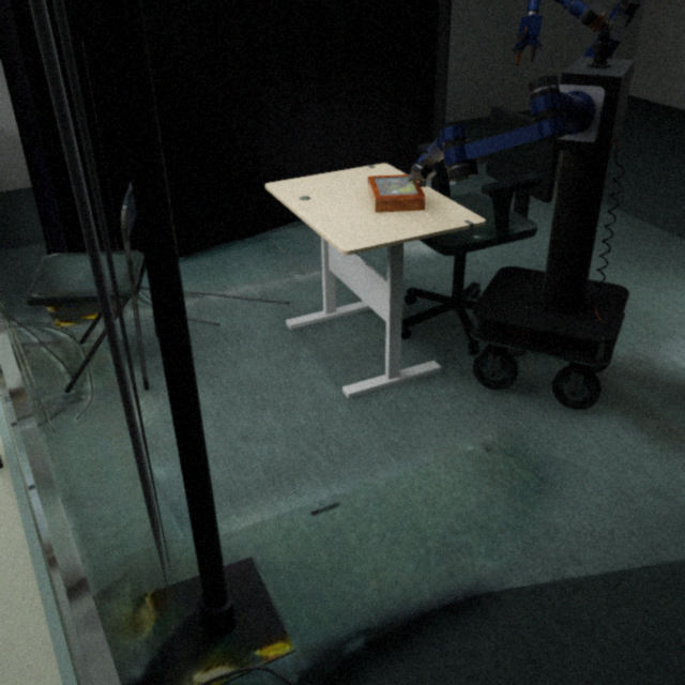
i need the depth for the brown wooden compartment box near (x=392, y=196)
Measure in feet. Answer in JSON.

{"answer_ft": 9}

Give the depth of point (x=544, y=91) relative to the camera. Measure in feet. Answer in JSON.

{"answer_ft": 7}

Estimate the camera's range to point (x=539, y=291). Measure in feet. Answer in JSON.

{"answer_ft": 10}

